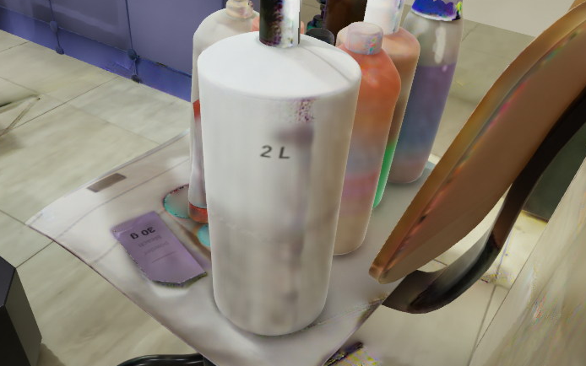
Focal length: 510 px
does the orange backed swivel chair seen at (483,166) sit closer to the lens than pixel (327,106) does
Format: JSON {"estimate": true}
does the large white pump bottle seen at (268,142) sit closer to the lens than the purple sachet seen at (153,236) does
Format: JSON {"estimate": true}
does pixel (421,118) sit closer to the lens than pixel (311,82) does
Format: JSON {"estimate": false}
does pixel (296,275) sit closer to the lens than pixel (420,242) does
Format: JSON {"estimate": false}
